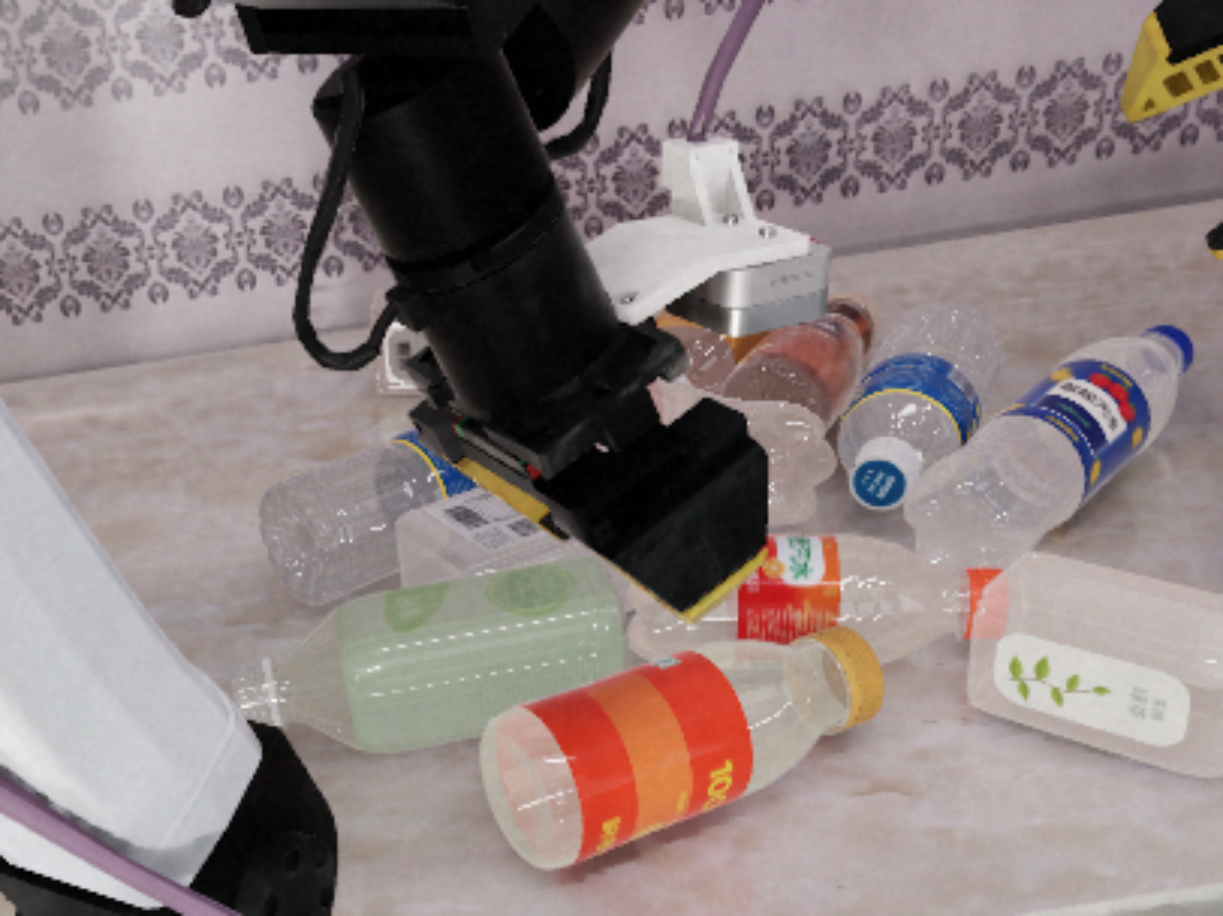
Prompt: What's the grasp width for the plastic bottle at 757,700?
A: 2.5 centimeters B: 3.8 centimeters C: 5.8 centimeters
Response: C: 5.8 centimeters

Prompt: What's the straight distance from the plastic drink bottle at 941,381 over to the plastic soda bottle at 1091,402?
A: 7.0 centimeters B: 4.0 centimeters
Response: A: 7.0 centimeters

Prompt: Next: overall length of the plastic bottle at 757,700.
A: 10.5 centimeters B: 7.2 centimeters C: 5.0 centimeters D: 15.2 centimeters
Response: D: 15.2 centimeters

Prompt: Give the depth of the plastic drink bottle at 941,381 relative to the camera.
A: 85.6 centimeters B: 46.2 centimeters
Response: A: 85.6 centimeters

